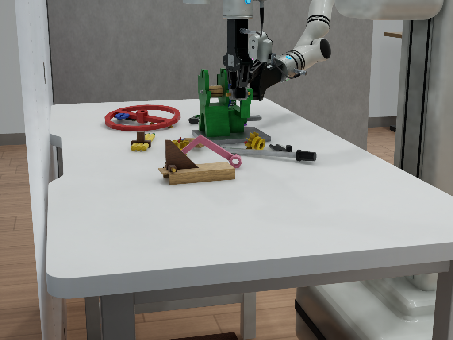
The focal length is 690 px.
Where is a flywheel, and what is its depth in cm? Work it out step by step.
Pixel: (140, 113)
Endpoints: (104, 121), (180, 114)
Apparent span = sqrt((180 - 104)**2 + (121 - 114)**2) = 76 px
True span ~ 17.4 cm
Distance from the camera = focal length * true span / apparent span = 690 * 17.4 / 76 = 158.0 cm
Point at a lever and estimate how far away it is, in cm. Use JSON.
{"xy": [186, 148], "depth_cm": 121.7}
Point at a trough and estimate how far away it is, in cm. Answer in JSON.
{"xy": [182, 167], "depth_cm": 113.2}
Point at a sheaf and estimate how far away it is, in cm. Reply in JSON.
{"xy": [140, 144], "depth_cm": 135.4}
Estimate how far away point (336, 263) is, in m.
0.833
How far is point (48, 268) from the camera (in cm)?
78.2
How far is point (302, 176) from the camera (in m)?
1.162
